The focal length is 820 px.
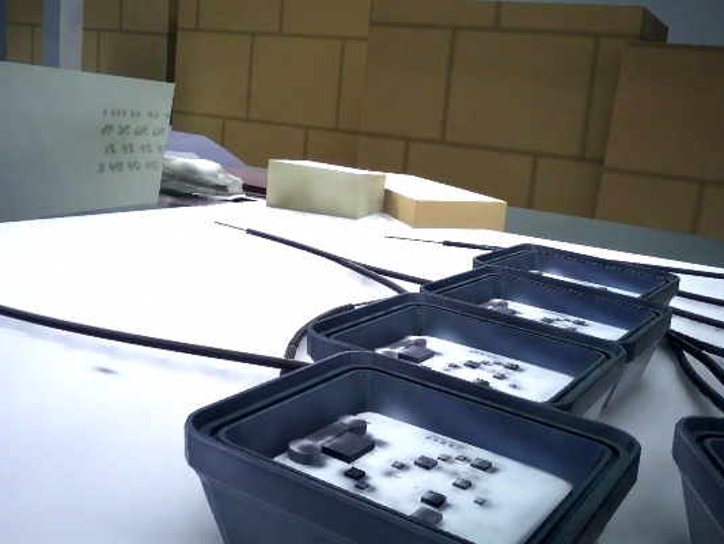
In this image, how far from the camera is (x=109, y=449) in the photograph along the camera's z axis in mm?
325

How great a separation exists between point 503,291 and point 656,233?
747mm

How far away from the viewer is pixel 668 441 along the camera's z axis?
0.39 meters

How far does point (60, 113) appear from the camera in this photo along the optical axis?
0.86 metres

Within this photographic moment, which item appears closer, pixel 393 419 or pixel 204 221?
pixel 393 419

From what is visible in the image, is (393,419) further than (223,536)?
Yes

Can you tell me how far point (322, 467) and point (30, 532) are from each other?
0.10 meters

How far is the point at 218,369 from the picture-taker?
0.43 metres

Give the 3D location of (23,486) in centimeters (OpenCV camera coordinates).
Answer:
(-11.9, 7.5, 29.1)

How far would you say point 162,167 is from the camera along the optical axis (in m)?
1.03

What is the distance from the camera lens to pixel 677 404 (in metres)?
0.44

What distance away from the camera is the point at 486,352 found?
0.40 m

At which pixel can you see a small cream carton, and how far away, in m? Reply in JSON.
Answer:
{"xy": [352, 188], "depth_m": 0.955}

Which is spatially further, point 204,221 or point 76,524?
point 204,221

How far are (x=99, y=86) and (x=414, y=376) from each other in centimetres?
69.7

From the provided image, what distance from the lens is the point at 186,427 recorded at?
24.5 cm

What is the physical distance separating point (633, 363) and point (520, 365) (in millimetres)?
71

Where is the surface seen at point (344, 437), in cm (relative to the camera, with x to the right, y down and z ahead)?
(-0.6, 5.7, 28.3)
